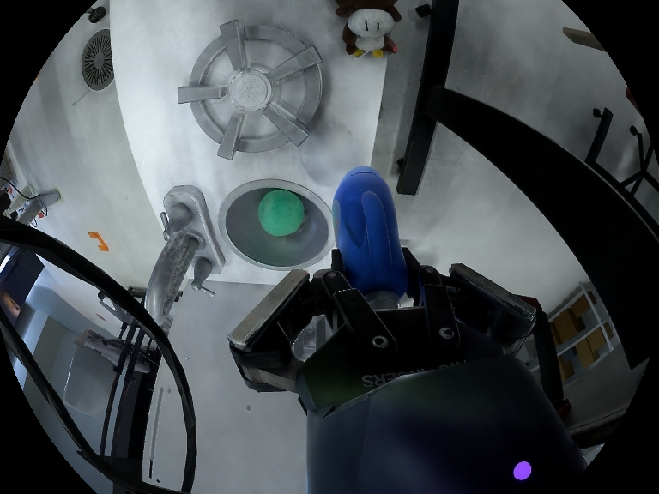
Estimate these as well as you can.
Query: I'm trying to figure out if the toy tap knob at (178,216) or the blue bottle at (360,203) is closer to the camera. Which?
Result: The blue bottle.
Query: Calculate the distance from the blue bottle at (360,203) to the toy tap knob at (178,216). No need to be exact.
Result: ~22 cm.
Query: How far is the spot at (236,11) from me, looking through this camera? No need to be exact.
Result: ~12 cm.
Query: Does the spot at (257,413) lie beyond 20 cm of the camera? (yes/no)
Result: Yes.
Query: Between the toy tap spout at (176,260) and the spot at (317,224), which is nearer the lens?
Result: The toy tap spout at (176,260).
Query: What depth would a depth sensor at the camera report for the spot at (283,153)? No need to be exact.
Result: ~23 cm.
